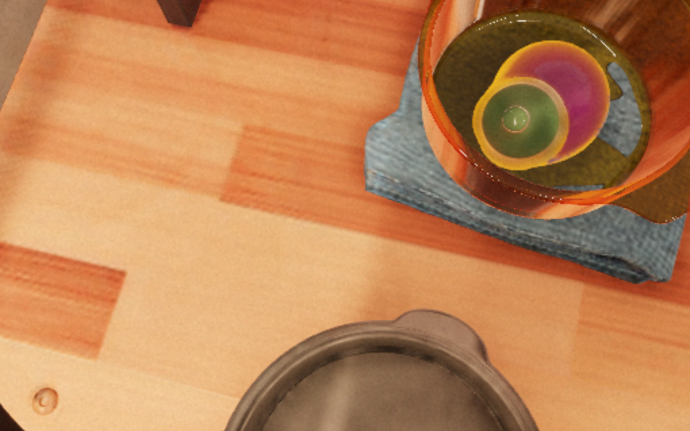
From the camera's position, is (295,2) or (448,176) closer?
(448,176)

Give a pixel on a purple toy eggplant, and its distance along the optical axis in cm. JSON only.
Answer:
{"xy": [568, 106], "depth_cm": 16.1}

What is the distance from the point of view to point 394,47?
224mm

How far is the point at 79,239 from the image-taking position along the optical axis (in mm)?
212

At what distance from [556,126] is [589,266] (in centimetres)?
7.9

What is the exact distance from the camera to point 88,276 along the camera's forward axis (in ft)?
0.69

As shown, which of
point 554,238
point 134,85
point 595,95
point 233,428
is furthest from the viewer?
point 134,85

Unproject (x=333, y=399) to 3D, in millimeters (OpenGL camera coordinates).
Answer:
(-2, -38, -131)

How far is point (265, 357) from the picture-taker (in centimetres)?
20.1

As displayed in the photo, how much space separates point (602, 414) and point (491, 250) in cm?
5.9

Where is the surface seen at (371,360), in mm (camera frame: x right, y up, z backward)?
(6, -30, -133)

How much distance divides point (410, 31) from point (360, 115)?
38 mm

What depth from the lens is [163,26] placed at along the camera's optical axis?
23.0 centimetres

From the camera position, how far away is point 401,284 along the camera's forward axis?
0.671 feet

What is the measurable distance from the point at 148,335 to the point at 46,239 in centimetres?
4.9

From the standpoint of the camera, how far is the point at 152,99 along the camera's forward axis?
8.80 inches

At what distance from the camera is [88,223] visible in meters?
0.21

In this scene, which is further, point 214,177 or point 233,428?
point 214,177
